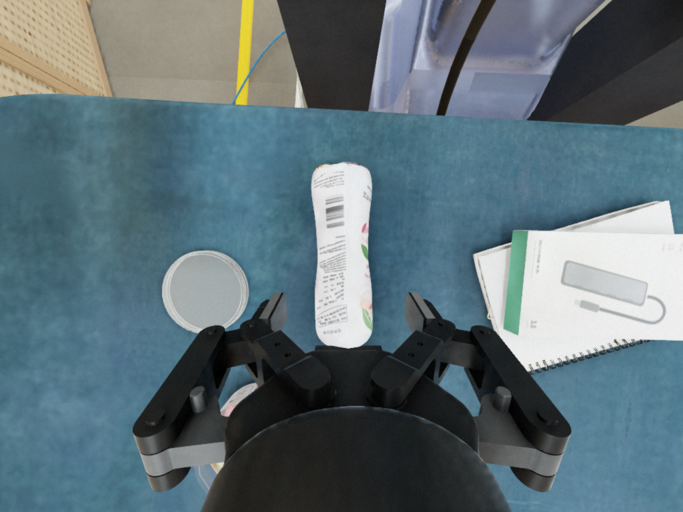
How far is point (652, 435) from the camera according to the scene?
0.302 meters

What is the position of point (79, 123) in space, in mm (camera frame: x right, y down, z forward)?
(-315, -159, 297)

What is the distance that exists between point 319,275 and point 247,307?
0.374 feet

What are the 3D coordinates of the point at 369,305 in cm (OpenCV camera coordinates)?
(2.9, 5.2, 25.9)

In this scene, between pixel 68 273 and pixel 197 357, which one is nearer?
pixel 197 357

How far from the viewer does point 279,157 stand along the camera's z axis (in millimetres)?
294

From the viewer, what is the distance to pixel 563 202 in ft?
0.952

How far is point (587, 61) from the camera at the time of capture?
0.425m

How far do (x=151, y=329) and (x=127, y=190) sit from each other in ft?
0.567

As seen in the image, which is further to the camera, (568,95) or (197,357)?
(568,95)

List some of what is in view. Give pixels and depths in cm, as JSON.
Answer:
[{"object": "white bottle", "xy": [335, 275], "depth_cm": 24.5}, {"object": "white usb hub box", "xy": [645, 297], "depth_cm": 25.2}]

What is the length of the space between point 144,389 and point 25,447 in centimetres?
17.7

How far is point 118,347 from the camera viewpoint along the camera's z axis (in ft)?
1.016

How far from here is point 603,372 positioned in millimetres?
299

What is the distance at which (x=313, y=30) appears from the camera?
0.359 meters

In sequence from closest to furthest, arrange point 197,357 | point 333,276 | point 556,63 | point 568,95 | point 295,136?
point 197,357, point 333,276, point 295,136, point 556,63, point 568,95

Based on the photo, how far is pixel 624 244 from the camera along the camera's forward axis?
24.7 centimetres

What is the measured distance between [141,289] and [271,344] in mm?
294
